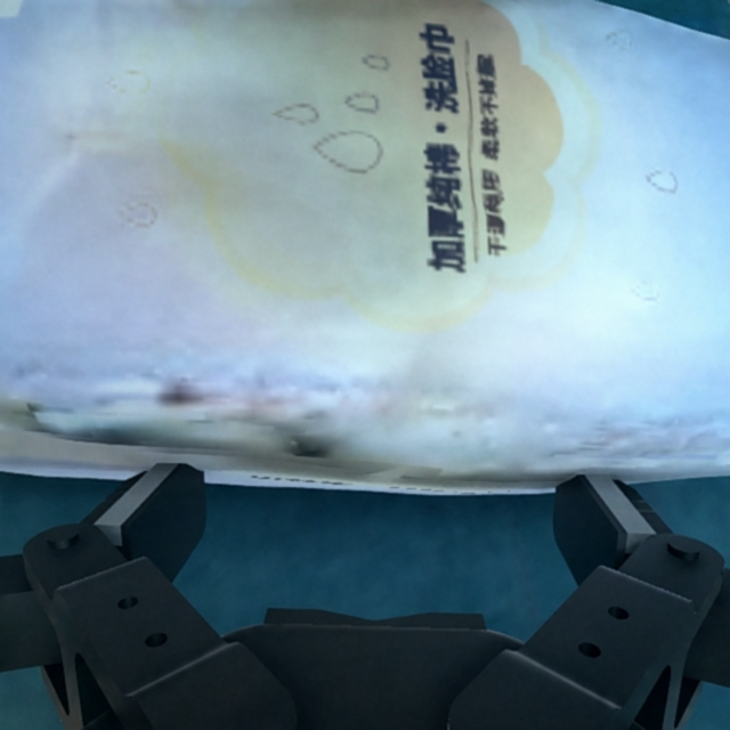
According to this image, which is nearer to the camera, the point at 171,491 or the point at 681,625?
the point at 681,625

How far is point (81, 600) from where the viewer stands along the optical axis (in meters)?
0.08

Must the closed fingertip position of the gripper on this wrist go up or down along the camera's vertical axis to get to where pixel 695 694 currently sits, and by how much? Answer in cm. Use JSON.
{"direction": "down", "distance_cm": 2.4}

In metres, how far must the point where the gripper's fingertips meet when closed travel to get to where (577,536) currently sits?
0.05

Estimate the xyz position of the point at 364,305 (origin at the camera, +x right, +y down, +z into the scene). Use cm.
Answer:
(0.0, -1.0, 10.6)

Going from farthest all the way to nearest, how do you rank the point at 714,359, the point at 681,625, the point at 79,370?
1. the point at 714,359
2. the point at 79,370
3. the point at 681,625

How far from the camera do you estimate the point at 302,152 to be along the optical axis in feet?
0.36

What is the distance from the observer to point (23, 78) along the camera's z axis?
0.362ft

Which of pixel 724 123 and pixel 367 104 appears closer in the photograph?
pixel 367 104

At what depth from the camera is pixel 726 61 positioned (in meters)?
0.15

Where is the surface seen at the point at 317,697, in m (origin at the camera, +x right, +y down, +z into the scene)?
(-0.006, 0.039, 0.071)

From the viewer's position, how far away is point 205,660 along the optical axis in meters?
0.07

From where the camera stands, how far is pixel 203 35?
114mm

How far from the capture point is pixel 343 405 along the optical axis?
0.11 metres

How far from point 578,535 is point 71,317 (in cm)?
10.7

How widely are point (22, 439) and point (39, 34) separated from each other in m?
0.08

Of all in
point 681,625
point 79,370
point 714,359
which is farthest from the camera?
point 714,359

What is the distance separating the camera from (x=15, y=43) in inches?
4.41

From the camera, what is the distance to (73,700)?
3.33 inches

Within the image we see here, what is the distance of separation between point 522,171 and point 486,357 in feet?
0.12

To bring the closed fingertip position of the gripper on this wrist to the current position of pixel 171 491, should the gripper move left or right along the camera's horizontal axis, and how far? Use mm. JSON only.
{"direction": "left", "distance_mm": 43}

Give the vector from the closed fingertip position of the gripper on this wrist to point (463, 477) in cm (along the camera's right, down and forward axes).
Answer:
(1.8, -0.4, -2.2)

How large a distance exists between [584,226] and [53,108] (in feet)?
0.33

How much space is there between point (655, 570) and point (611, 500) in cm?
2.6

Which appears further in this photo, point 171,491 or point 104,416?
point 171,491

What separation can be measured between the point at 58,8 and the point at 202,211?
0.165 feet

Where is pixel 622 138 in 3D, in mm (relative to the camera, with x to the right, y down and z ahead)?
(53, -47, 126)
